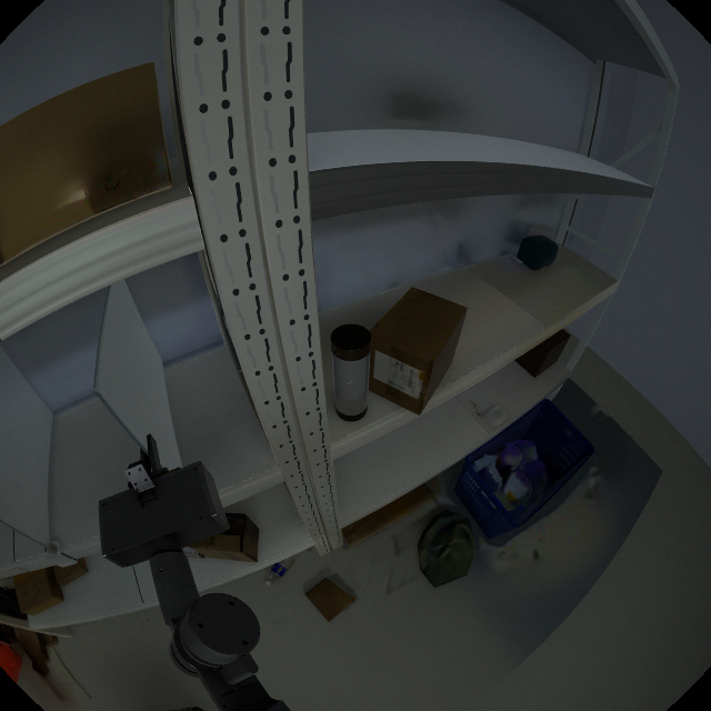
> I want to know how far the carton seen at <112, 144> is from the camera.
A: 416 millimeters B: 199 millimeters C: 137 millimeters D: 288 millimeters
B
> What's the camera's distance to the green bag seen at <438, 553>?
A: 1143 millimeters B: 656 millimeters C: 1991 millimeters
A
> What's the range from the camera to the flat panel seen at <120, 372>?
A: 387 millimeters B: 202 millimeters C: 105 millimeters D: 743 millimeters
A
